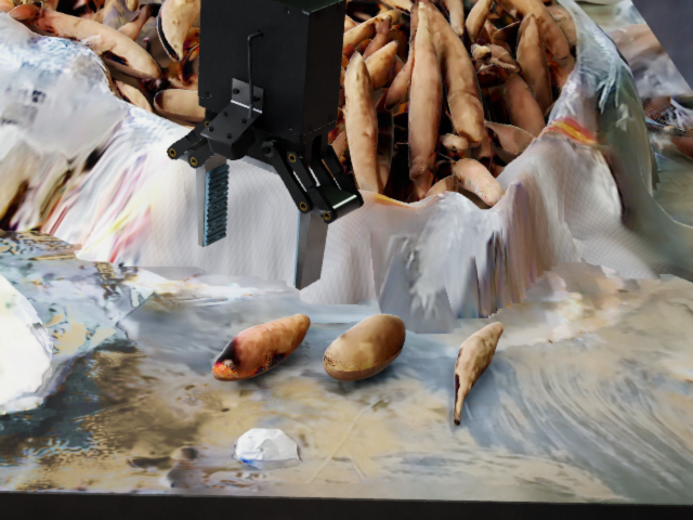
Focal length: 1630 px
(1) What depth does the camera see pixel (617, 184) at?
A) 5 ft
B) 7 ft
Solution: A
(2) Please give distance of the sweet potato at pixel (360, 91) from pixel (302, 418). I need it in feet. A rough figure will do.
Solution: 1 ft
(3) How far apart, point to point, are pixel (148, 283) and pixel (499, 270)? I need it in feet. A rough figure will do.
Solution: 1 ft
(4) How far from the camera would you say pixel (295, 456) is?
A) 2 ft
B) 4 ft
Solution: B
